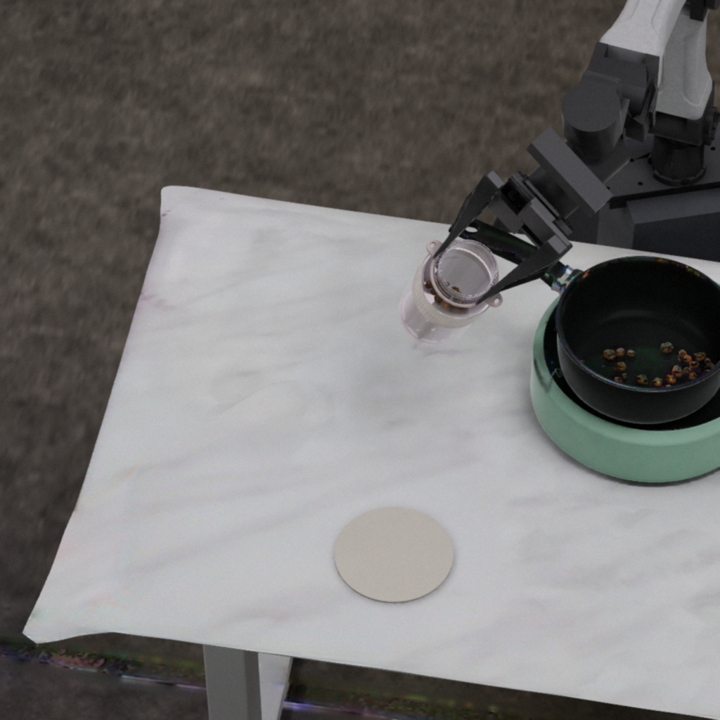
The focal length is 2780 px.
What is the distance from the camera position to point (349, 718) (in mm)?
3662

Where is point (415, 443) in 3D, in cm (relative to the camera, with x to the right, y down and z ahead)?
(6.0, 9.1, 303.8)

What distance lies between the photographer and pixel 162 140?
438.4 cm

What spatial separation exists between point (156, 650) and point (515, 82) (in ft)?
4.029

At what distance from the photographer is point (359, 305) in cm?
317.3

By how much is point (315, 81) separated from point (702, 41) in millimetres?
1462

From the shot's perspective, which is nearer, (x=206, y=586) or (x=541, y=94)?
(x=206, y=586)

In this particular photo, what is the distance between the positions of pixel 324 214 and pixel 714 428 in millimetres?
590

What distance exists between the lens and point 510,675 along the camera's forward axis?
283.5cm

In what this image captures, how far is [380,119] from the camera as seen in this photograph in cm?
441.3

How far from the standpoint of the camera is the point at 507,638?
2.865 meters

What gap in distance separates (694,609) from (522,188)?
1.640 ft

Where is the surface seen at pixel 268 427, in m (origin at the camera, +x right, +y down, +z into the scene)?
(-0.101, 0.074, 3.055)

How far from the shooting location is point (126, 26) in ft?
14.969

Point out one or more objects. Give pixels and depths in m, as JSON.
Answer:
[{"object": "cream round coaster", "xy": [381, 562], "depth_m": 2.926}]

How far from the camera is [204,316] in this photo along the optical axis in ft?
10.379

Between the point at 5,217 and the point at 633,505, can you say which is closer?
the point at 633,505

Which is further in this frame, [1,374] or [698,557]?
[1,374]
